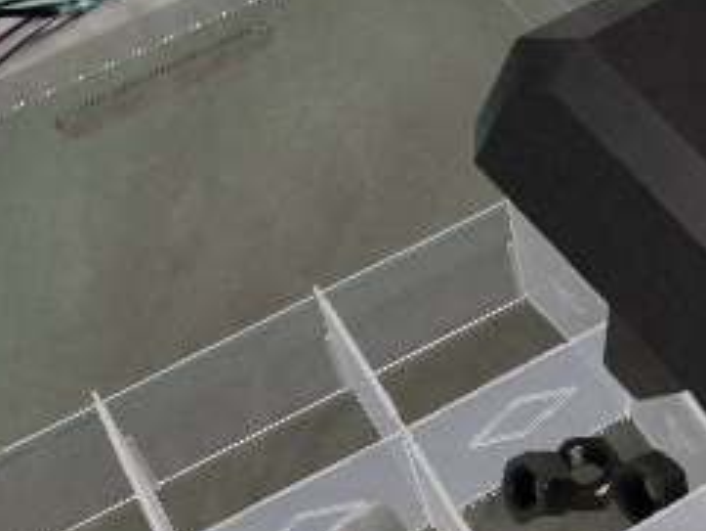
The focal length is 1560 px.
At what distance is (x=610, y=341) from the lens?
0.294 meters

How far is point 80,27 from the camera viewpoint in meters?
0.674

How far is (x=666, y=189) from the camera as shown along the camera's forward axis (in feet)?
0.657

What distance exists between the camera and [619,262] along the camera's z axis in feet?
0.693

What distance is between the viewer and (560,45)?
0.686 ft
